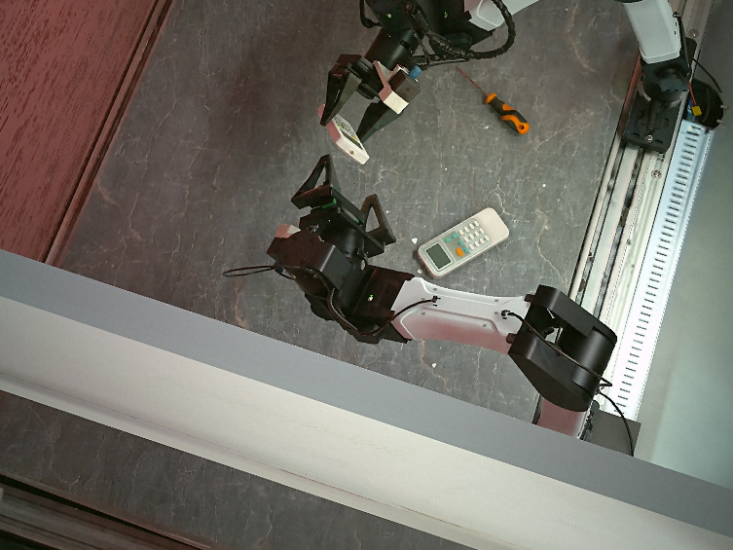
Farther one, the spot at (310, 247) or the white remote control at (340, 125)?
the white remote control at (340, 125)
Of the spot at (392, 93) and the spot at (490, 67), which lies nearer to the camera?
the spot at (392, 93)
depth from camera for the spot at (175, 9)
about 2.22 m
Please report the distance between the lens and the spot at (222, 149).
about 2.14 m
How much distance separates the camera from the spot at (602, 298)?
about 2.10 m
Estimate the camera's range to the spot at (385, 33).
about 1.97 m
